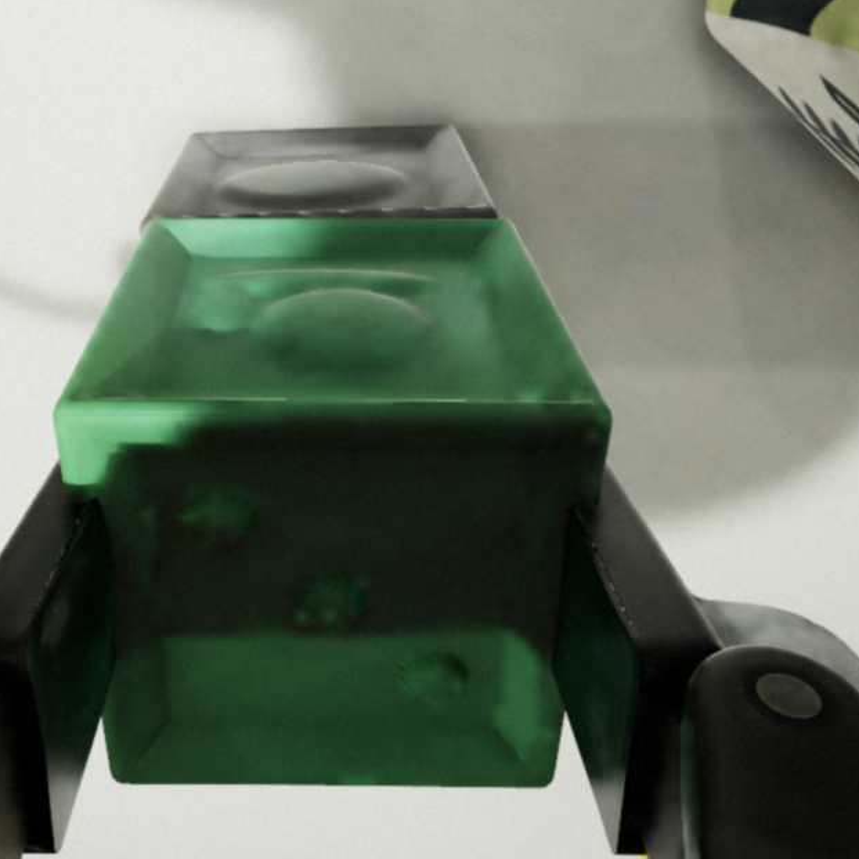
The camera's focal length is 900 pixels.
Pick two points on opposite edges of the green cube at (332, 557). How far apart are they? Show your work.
Physical size ≈ 7.3 cm
Opposite edges: (332, 218), (332, 785)
Size in the image = 785 - 218 = 567 px
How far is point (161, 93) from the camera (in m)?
0.179
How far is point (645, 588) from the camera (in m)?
0.076
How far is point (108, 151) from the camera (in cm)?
18.4
